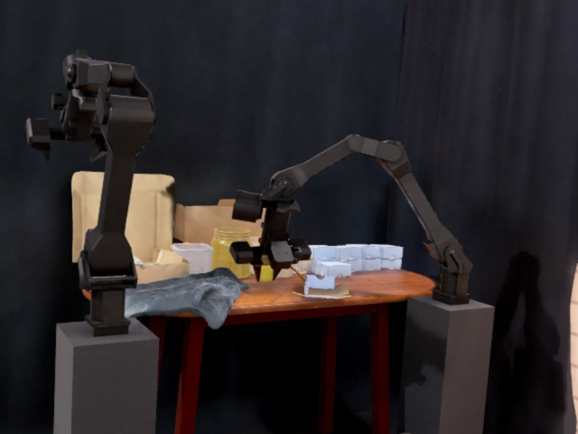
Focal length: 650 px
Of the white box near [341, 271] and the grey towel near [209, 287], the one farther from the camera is the white box.
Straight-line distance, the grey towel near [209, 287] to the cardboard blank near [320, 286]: 0.31 m.
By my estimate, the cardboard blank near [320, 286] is 1.55 m from the camera.
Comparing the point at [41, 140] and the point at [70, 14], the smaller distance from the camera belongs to the point at [41, 140].
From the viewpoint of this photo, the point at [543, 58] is 1.65 m away.
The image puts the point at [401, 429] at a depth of 1.57 m.
